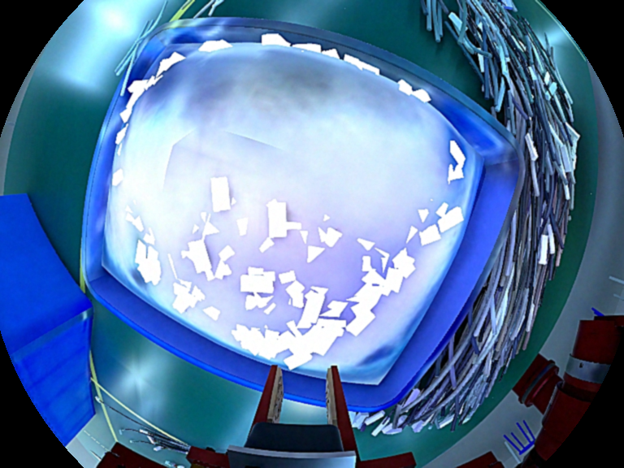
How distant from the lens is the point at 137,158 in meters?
0.114

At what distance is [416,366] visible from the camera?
15.7 cm

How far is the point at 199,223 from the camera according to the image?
0.131 meters

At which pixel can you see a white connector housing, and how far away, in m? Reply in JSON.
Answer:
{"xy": [316, 297], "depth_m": 0.133}

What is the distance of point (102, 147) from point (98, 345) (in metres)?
0.289

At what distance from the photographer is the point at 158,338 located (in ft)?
0.492

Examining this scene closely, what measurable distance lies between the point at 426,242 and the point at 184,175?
0.520 feet

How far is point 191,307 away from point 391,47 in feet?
0.909

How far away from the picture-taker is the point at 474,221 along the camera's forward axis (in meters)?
0.160

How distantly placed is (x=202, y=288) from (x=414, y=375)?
18.4 centimetres

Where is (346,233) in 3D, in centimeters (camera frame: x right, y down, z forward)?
(2.0, 0.0, 13.1)

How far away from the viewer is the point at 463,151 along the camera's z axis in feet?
0.438

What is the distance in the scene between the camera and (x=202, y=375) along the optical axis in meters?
0.197

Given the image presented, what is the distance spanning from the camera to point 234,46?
0.113 metres

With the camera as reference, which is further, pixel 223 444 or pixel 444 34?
pixel 223 444

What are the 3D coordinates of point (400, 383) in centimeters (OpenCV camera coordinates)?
(8.0, 13.6, 16.2)

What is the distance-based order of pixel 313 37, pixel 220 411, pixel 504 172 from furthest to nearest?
pixel 220 411 > pixel 504 172 > pixel 313 37

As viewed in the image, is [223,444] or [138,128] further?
[223,444]
